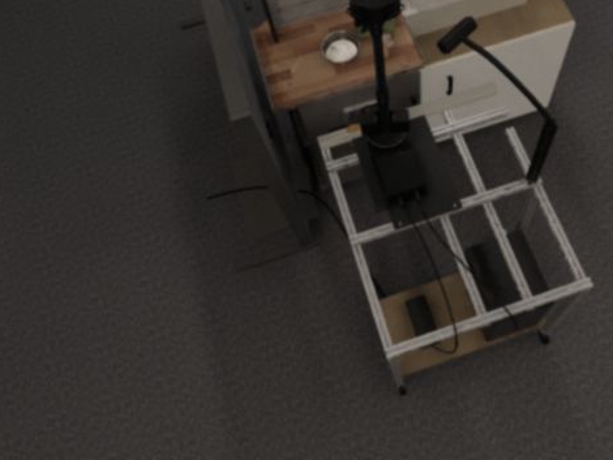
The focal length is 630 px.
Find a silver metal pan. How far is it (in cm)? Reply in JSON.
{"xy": [342, 48], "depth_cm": 162.4}
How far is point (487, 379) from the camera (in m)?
1.82
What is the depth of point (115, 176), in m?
2.17
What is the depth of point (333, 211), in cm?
207.3
